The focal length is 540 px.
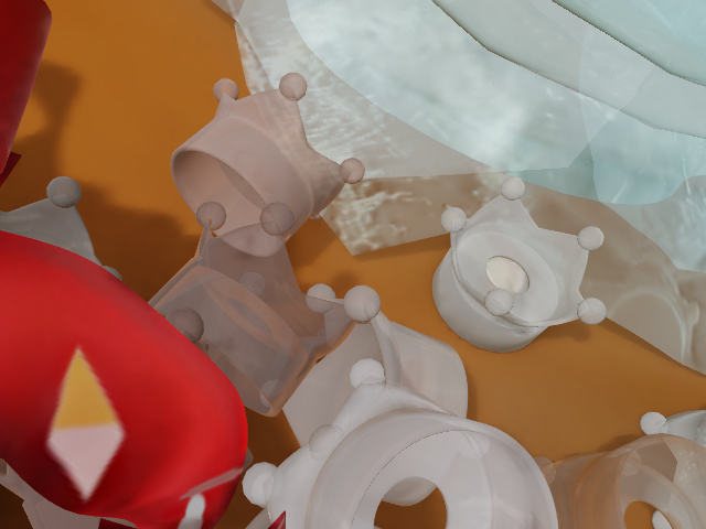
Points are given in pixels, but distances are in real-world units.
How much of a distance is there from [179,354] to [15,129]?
0.125 feet

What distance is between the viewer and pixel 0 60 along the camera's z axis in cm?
6.4

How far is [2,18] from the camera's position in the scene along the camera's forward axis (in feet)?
0.22

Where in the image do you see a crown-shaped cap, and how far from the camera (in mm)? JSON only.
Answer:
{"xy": [373, 443], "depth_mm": 82}

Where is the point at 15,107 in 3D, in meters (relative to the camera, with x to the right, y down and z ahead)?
(-0.042, -0.019, 0.066)

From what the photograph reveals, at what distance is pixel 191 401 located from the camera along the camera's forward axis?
0.180 ft

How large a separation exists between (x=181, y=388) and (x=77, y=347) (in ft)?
0.04

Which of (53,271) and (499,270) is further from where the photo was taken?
(499,270)

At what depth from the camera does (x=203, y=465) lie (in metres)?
0.06

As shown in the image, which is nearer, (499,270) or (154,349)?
(154,349)

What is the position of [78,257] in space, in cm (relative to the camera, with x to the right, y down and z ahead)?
(-3.2, -0.1, 6.3)

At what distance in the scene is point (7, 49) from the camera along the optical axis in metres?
0.07

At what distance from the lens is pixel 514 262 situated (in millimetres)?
172

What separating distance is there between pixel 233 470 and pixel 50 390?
0.81 inches

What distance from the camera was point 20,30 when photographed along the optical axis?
0.07 m

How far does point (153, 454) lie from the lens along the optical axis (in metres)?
0.05

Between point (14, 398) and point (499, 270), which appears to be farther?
point (499, 270)

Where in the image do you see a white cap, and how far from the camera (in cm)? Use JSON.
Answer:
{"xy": [492, 300], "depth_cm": 13.9}
